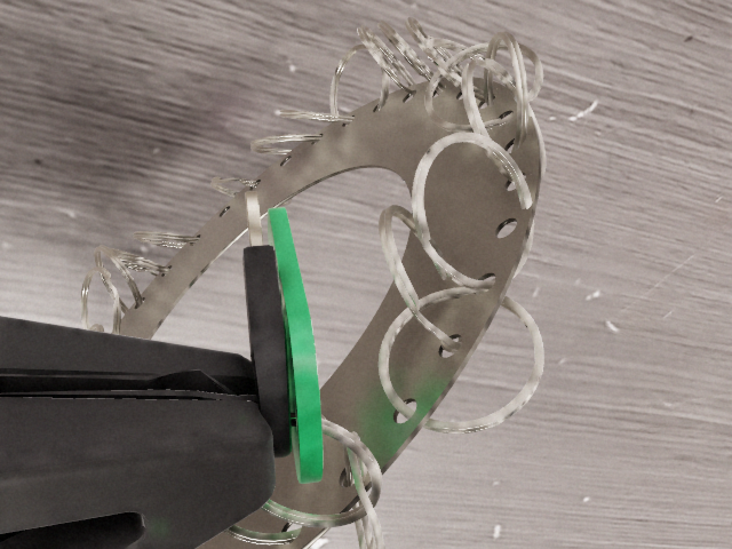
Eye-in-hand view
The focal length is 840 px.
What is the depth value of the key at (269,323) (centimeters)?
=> 9.3 cm.
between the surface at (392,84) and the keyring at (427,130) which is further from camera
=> The surface at (392,84).
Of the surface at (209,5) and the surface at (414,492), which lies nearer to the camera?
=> The surface at (209,5).
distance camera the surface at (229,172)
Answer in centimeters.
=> 26.7 cm.
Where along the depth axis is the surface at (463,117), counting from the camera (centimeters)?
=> 16.9 cm.
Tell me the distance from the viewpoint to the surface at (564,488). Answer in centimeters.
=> 35.9 cm.
